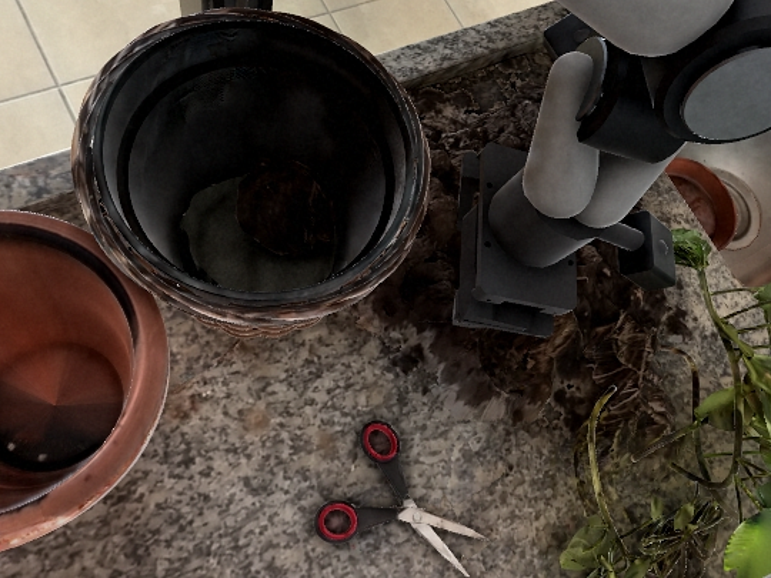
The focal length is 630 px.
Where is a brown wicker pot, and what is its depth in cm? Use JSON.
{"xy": [206, 84], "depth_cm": 42.1}
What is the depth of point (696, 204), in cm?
87.6
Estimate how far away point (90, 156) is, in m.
0.35
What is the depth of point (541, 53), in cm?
67.9
